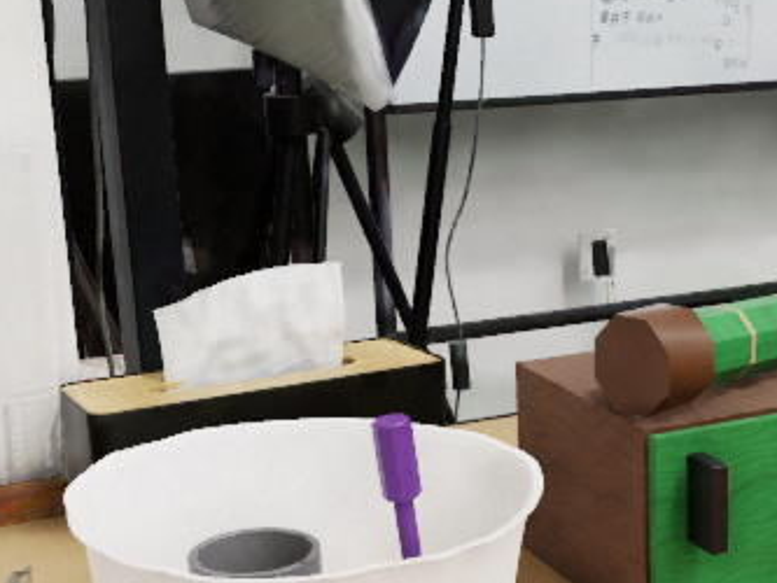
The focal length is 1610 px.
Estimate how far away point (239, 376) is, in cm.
104.6
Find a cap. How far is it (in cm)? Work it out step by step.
Position in the image: (628, 367)
Opposite edges: (595, 360), (714, 360)
Size in pixels = 714 - 595 = 119 px
Physical size: about 6.0 cm
Distance from the camera = focal length * physical size / size in pixels = 1610 * 6.0 / 119 = 81.2 cm
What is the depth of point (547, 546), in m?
0.91
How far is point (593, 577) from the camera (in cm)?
86.4
